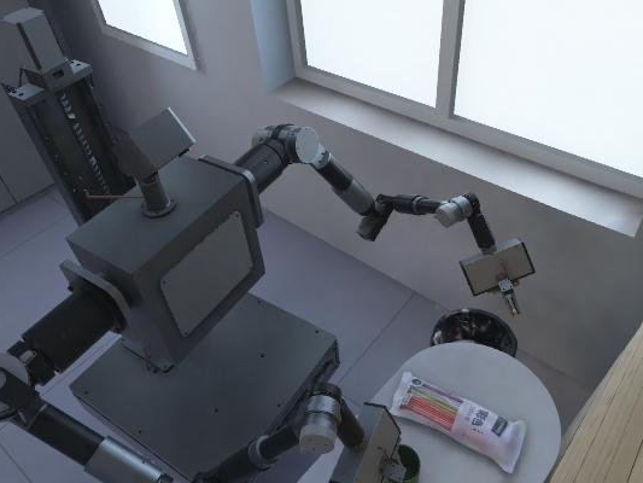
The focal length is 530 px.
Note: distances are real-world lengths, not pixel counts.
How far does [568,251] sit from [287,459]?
40.06 inches

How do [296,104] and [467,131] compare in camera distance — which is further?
[296,104]

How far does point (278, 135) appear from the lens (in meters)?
1.261

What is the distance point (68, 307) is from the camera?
91.7 centimetres

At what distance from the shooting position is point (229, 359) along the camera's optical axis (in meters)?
1.448

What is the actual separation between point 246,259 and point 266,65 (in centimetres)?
99.3

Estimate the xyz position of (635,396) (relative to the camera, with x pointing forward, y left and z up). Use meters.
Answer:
(0.743, -0.438, -0.217)

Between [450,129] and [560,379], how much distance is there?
887 mm

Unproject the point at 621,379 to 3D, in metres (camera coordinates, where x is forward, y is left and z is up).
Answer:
(0.940, -0.531, -0.244)

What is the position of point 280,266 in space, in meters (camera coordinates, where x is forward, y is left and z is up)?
(2.203, 0.169, -0.102)

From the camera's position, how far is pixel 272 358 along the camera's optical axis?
1440mm

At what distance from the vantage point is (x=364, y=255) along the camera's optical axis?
2144 millimetres

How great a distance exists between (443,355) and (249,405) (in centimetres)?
50.8

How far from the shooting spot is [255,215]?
3.851ft

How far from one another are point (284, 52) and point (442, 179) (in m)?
0.778

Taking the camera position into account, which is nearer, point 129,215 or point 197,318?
point 129,215

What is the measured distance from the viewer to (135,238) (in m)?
0.959

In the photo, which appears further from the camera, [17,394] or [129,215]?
[129,215]

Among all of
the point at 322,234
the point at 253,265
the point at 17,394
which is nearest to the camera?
the point at 17,394

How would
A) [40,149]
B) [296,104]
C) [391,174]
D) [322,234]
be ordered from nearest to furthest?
[40,149], [391,174], [296,104], [322,234]

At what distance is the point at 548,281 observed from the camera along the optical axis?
1.566 m

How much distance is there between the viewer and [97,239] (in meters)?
0.965

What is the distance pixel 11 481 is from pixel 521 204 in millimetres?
1731
